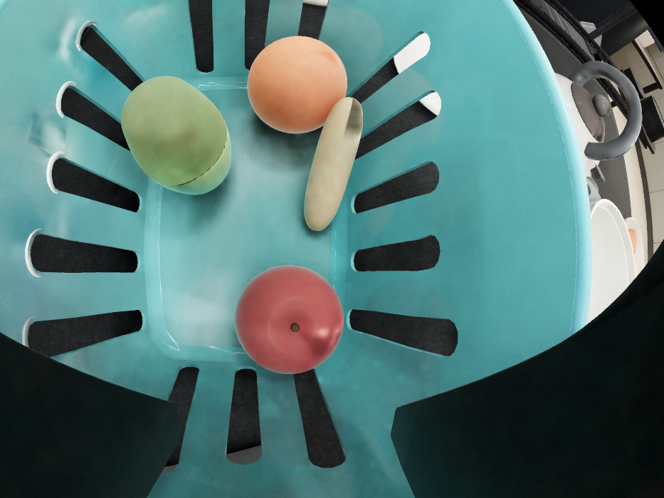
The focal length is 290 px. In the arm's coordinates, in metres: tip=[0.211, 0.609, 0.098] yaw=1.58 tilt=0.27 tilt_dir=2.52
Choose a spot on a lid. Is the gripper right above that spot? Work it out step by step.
Lid: at (589, 115)
Spot straight below the gripper: (273, 371)
Offset right in the picture: about 0.245 m
Offset up in the picture: about 0.172 m
Picture right, in the arm's axes = (cos(yaw), sin(yaw)) = (cos(1.58), sin(1.58)) = (-0.009, 1.000)
Picture up, in the arm's axes = (-sin(yaw), cos(yaw)) = (-1.000, -0.009)
Move = offset right * picture right + offset up * picture up = 0.245 * (-0.009, 1.000) + 0.172 * (-1.000, -0.009) = (-0.174, 0.243) m
New position = tip + move = (0.211, 0.609) + (-0.174, 0.243) = (0.037, 0.852) m
Distance to move = sqrt((-0.174)^2 + 0.243^2) = 0.299 m
Lined up (within 0.02 m)? 0.299 >= 0.02, so no
